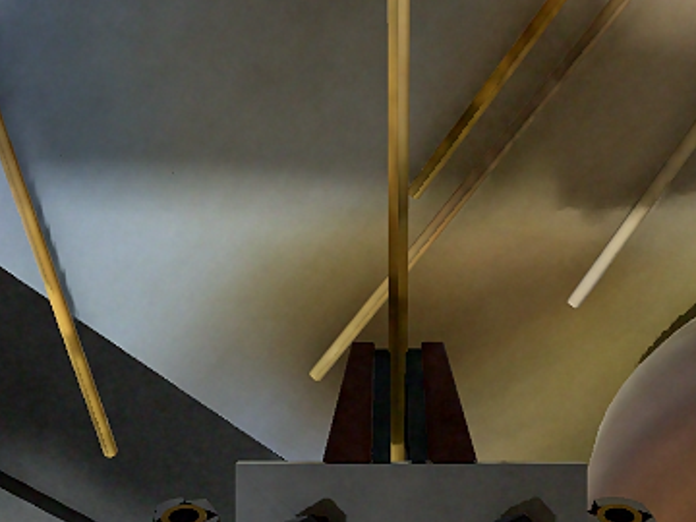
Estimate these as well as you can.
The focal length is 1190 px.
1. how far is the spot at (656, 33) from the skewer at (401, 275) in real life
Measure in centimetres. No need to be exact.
12 cm
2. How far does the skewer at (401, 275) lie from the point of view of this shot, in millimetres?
213 mm
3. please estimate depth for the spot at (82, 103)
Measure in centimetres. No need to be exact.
31 cm
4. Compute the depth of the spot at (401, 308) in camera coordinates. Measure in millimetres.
215 mm
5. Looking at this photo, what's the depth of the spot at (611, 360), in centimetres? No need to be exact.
34 cm
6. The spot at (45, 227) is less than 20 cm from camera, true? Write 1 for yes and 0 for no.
0
